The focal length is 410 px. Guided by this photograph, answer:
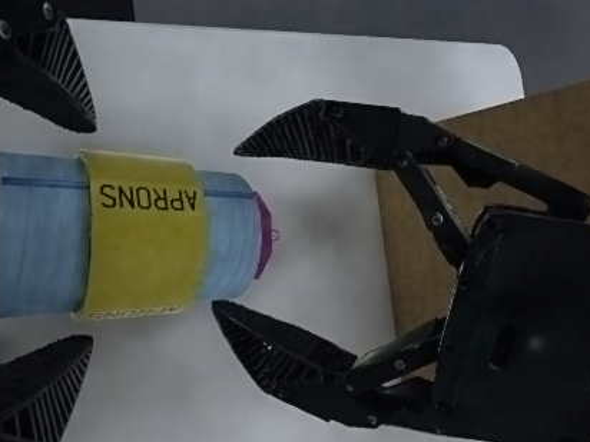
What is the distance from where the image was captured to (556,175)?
0.253 metres

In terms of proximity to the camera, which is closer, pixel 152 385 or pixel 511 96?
pixel 152 385

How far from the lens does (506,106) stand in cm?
26.7

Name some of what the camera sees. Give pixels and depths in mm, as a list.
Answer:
- apron roll (47, 239): 137 mm
- sleeve (156, 238): 158 mm

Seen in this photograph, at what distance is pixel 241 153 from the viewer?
0.199 meters

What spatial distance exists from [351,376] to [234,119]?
17.3cm

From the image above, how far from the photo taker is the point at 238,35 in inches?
10.82

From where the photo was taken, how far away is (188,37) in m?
0.251

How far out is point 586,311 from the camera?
14.0 centimetres

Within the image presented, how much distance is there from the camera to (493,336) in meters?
0.150

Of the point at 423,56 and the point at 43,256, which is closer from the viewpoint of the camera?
the point at 43,256

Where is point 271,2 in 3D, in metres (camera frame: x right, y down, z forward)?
(-0.081, -0.686, 1.277)

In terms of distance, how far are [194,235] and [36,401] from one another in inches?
3.15

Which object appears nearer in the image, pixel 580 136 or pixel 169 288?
pixel 169 288

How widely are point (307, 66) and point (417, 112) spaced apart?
12.9cm

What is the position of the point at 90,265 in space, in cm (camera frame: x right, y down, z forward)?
(-7.6, 1.6, 14.4)

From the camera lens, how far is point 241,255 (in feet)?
0.619

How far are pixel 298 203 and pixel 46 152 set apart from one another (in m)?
0.168
